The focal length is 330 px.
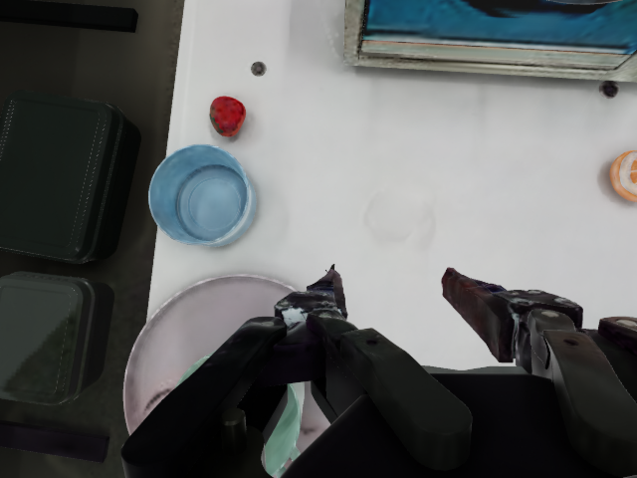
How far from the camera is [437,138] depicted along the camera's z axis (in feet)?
1.36

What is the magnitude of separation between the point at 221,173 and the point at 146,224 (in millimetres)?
728

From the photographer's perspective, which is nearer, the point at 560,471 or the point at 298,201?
the point at 560,471

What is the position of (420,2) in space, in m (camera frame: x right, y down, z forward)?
(0.097, -0.224, 0.314)

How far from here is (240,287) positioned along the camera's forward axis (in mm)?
407

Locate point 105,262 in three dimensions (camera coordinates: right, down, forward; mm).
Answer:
(-657, 72, 1020)

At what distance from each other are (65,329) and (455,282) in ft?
3.33

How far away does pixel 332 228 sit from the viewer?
1.352ft

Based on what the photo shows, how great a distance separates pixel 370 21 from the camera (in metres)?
0.34

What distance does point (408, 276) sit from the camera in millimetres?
402

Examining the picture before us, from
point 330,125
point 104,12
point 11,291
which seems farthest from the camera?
point 104,12

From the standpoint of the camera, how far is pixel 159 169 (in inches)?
14.64

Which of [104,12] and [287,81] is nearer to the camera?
[287,81]

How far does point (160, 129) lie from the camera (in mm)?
1048

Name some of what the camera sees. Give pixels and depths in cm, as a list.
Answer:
- blue bowl [202, 177]: 42.2 cm
- small red fruit [226, 122]: 39.2 cm

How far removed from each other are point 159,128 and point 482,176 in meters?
0.99

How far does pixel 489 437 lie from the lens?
0.06 meters

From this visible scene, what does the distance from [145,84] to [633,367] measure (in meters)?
1.28
